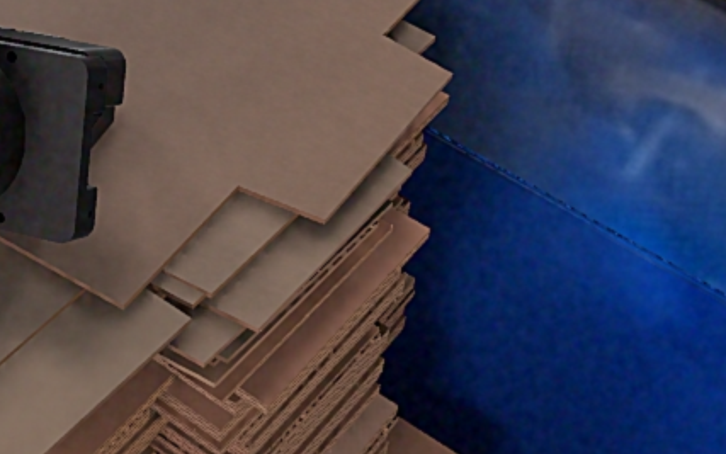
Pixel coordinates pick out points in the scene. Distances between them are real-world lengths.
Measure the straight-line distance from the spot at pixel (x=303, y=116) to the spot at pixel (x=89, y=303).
5.1 inches
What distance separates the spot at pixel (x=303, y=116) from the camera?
23.6 inches
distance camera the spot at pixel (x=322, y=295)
23.0 inches
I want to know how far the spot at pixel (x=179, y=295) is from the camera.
21.0 inches
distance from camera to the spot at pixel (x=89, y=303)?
20.7 inches
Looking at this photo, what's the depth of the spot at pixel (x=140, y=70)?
23.9 inches
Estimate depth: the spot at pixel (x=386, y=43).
25.1 inches
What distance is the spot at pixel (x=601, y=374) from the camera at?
29.3 inches
